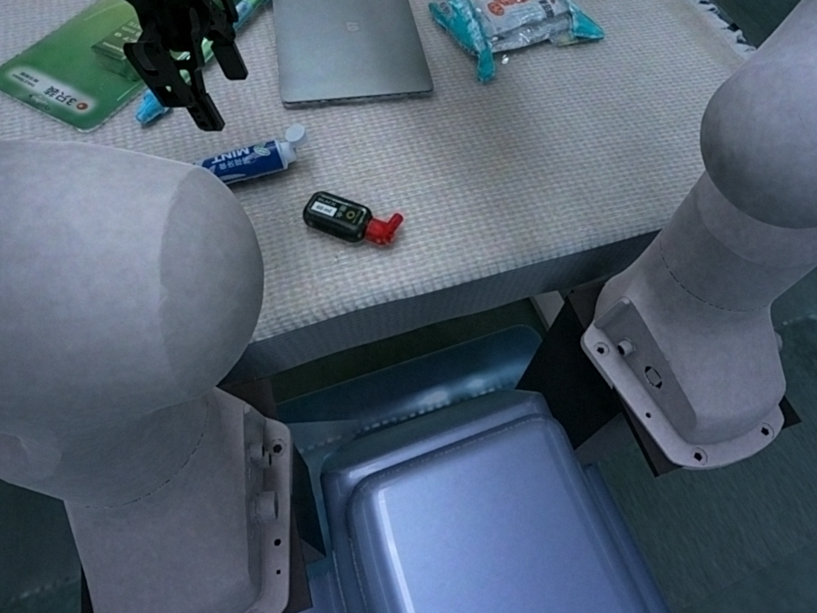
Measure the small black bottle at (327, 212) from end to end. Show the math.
Real size ≈ 7.7 cm
Edge pixels: (305, 204), (367, 228)
Size in the image = √((367 − 305)² + (228 − 204)²) = 66 px
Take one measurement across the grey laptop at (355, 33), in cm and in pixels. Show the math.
Real size ≈ 21.2 cm
Edge pixels: (275, 40), (417, 29)
Size in the image = √((417 − 275)² + (40 − 29)²) = 142 px
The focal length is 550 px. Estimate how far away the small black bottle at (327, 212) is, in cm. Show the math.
Depth = focal length × real size ÷ size in the image = 550 × 7.7 ÷ 66 = 64.2 cm
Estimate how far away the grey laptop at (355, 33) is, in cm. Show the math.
Depth = focal length × real size ÷ size in the image = 550 × 21.2 ÷ 142 = 82.1 cm
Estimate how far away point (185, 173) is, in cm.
20.2
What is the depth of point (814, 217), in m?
0.283
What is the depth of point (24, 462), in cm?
26.7
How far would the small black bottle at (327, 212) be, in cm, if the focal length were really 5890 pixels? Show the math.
Depth = focal length × real size ÷ size in the image = 5890 × 7.7 ÷ 66 = 687.2 cm
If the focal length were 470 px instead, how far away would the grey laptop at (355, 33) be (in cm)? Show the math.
Depth = focal length × real size ÷ size in the image = 470 × 21.2 ÷ 142 = 70.2 cm
